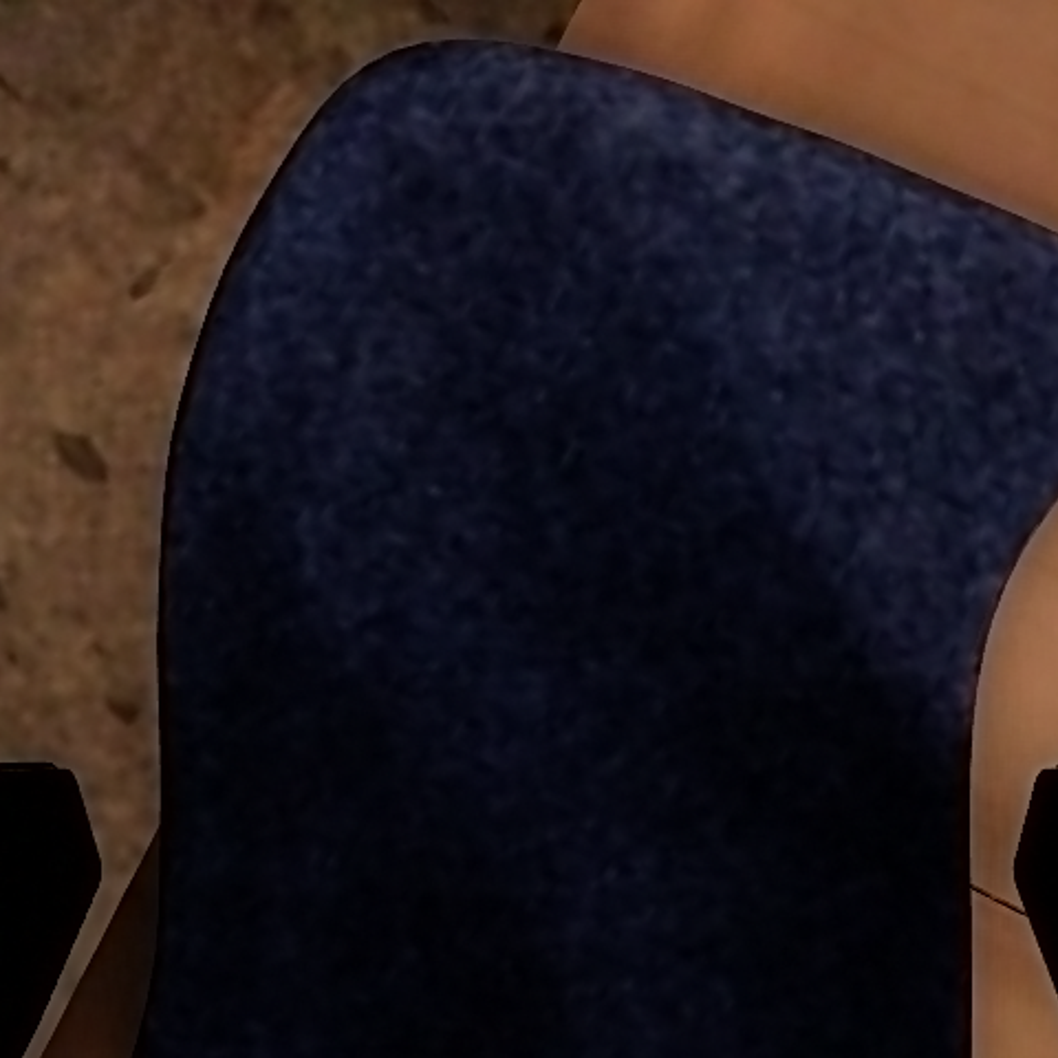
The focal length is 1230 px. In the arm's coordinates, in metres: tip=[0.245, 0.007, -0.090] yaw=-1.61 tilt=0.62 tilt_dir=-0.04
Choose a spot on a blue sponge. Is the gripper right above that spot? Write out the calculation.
Blue sponge: at (708, 655)
Where the gripper would land: (557, 807)
Gap right in the picture ≈ 0.012 m
Gap up in the picture ≈ 0.011 m
Picture right, in the arm's axes = (cos(yaw), sin(yaw)) = (cos(-1.61), sin(-1.61)) = (-0.039, -0.999)
Picture up, in the arm's axes = (-sin(yaw), cos(yaw)) = (0.999, -0.039)
Move = gap right × picture right + gap up × picture up = 0.012 × (-0.039, -0.999) + 0.011 × (0.999, -0.039) = (0.011, -0.012) m
Goal = tip + move = (0.245, 0.007) + (0.011, -0.012) = (0.256, -0.005) m
Length of the move = √(0.011² + (-0.012)²) = 0.016 m
Lined up (within 0.02 m)? 0.016 < 0.02, so yes
